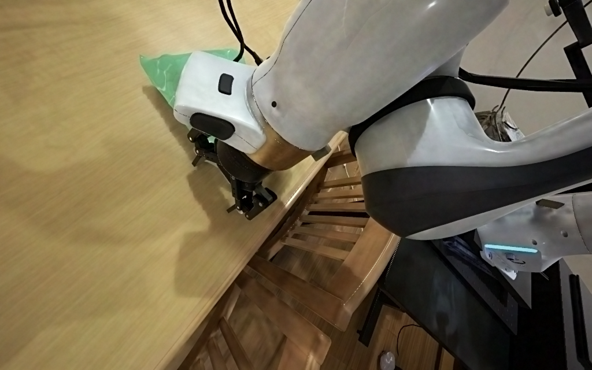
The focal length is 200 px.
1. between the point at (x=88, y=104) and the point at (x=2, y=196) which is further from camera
The point at (x=88, y=104), I'd say.
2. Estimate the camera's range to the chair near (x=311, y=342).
Looks like 27 cm.
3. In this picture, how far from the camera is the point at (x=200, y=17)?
Around 39 cm.
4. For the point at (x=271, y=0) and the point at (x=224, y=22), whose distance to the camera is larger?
The point at (x=271, y=0) lies farther out.
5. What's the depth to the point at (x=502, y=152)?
The depth is 12 cm.
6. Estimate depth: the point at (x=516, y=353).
Close to 52 cm.
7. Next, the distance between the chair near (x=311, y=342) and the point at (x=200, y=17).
~60 cm
